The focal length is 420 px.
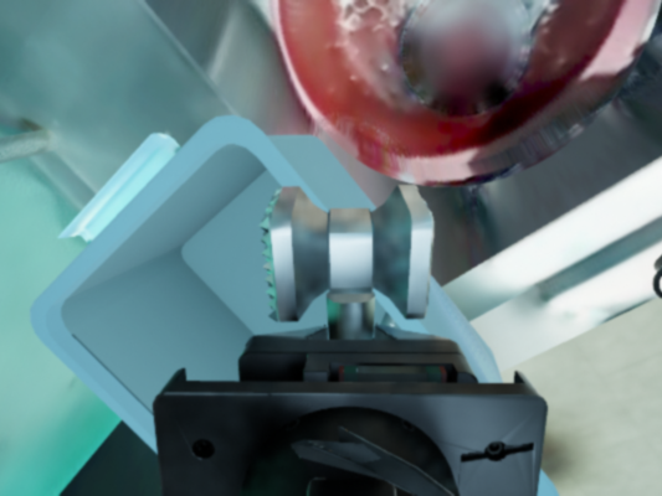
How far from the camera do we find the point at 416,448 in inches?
3.79

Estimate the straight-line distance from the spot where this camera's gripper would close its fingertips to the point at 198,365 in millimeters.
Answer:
276

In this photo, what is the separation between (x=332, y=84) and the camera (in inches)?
24.13

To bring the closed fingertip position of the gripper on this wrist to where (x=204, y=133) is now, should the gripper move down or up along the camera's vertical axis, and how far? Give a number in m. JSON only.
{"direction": "up", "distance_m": 0.115}

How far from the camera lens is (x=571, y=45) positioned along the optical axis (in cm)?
56.2

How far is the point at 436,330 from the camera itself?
32.9 centimetres

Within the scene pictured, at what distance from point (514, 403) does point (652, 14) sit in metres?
0.547

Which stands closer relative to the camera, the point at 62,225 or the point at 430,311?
the point at 430,311

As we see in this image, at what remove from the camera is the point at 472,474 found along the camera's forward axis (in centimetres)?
10.9

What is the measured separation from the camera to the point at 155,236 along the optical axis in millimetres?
364

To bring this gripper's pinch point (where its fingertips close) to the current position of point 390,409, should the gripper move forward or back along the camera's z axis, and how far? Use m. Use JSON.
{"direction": "back", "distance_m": 0.104}

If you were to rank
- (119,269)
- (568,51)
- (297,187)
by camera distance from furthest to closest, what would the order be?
(568,51) → (119,269) → (297,187)

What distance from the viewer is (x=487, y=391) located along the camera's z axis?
0.105 metres

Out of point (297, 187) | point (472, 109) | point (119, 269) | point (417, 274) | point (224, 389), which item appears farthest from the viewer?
point (472, 109)

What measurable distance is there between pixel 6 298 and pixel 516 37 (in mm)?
694

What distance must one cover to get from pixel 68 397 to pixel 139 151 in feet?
0.783

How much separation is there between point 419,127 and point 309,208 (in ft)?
1.770

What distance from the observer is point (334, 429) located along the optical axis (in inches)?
3.81

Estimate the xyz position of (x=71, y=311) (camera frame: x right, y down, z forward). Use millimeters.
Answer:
(-221, 55, 365)

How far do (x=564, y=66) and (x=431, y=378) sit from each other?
62.0 cm

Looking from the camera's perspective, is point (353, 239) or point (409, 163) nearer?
point (353, 239)

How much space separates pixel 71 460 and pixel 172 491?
12.40 inches

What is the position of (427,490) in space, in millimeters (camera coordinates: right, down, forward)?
(15, 37, 64)

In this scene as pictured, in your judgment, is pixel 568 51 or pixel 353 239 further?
pixel 568 51

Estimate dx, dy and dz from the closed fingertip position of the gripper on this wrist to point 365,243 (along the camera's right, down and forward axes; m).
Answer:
(0.003, -0.047, -0.054)

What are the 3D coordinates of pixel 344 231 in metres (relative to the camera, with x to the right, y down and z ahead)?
(0.005, -0.006, 0.156)

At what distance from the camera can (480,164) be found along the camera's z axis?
0.580 metres
